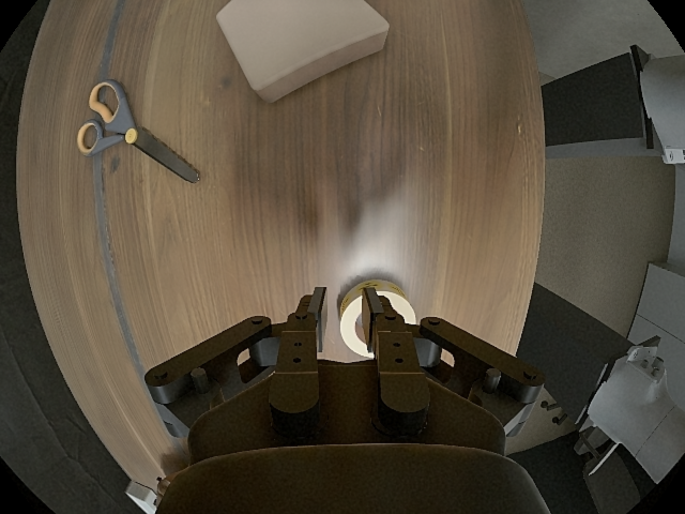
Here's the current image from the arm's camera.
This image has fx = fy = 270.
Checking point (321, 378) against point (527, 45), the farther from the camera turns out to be point (527, 45).
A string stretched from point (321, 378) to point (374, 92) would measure 21.3 cm.
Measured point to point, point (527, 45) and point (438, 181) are 19.3 cm apart.
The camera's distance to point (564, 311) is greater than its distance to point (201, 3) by 31.6 cm.
